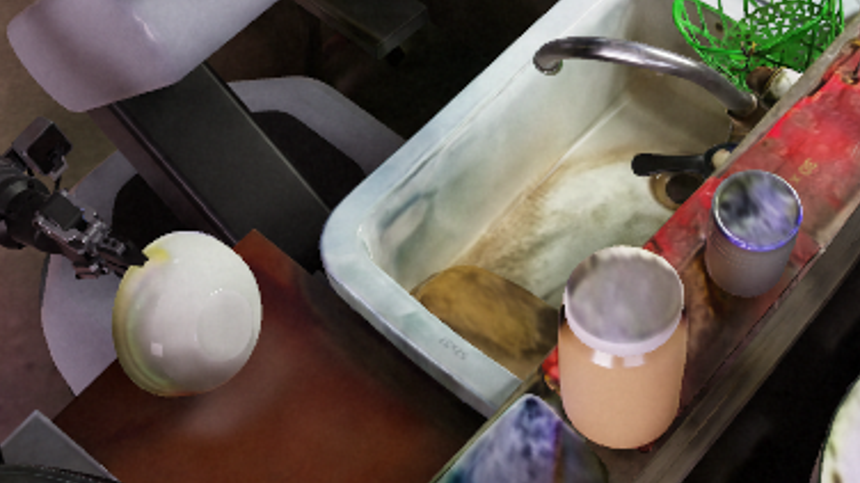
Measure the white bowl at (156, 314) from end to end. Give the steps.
Physical span ≈ 14.0 cm
Edges: (186, 231), (186, 395)
Span in the image = 395 − 231 = 164 px
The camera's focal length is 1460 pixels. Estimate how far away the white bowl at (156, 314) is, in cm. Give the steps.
Depth = focal length × physical span / span in the image = 1460 × 14.0 / 164 = 124.6 cm
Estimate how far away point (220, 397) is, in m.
1.311
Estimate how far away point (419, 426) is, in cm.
127.8
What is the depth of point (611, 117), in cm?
162.4
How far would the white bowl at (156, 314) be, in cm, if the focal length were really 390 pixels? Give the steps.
Depth = focal length × physical span / span in the image = 390 × 14.0 / 164 = 33.3 cm
